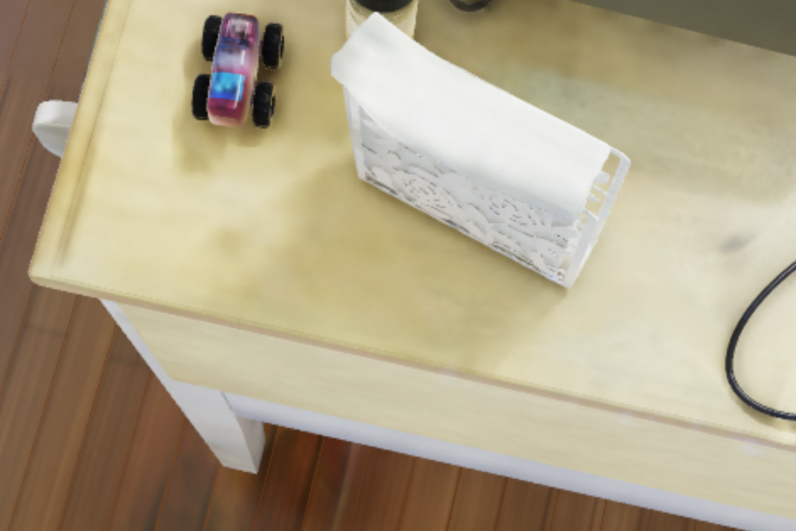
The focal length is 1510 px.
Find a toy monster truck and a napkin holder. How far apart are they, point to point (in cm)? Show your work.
Toy monster truck: at (235, 51), depth ≈ 94.6 cm
Napkin holder: at (580, 244), depth ≈ 87.2 cm
Offset in the image plane ≈ 24.4 cm
Depth offset = 94.6 − 87.2 = 7.4 cm
Total distance = √(offset in the image plane² + depth offset²) = √(24.4² + 7.4²) = 25.5 cm
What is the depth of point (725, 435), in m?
0.962
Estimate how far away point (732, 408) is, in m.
0.954
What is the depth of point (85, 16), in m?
1.974
